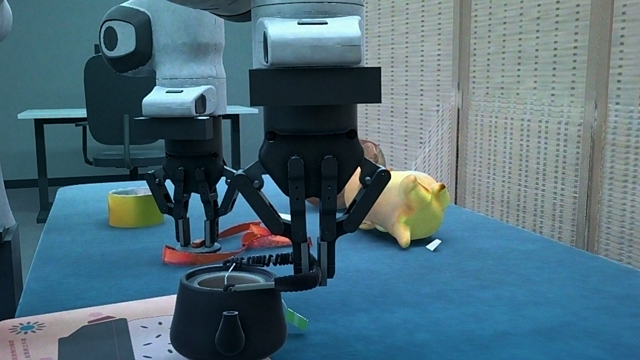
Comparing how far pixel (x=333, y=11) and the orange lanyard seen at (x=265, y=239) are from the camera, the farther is the orange lanyard seen at (x=265, y=239).
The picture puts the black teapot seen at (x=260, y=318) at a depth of 21.0 inches.
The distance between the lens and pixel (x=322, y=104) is 18.5 inches.
